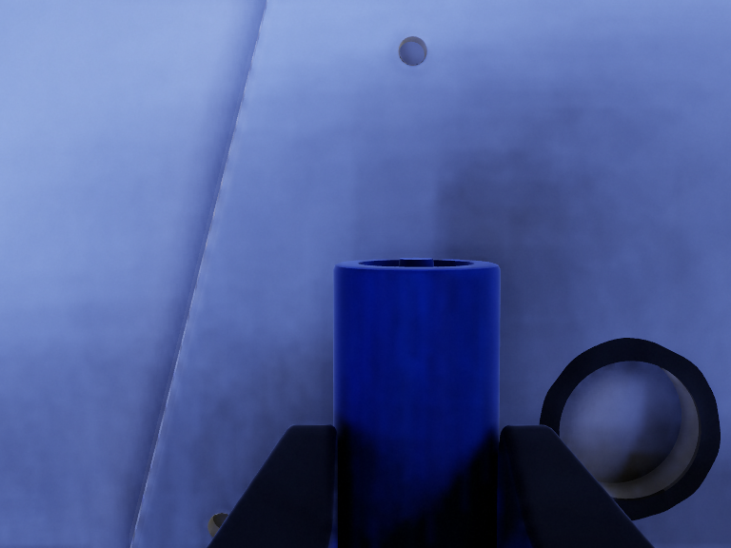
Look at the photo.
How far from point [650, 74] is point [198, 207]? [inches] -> 2.3
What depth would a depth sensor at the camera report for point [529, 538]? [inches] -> 3.1
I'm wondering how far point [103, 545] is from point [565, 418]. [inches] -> 2.4
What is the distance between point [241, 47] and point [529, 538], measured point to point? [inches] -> 3.2
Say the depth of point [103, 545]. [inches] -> 5.6
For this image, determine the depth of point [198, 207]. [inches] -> 5.4
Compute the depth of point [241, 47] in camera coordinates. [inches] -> 5.4
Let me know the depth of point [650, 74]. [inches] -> 5.1
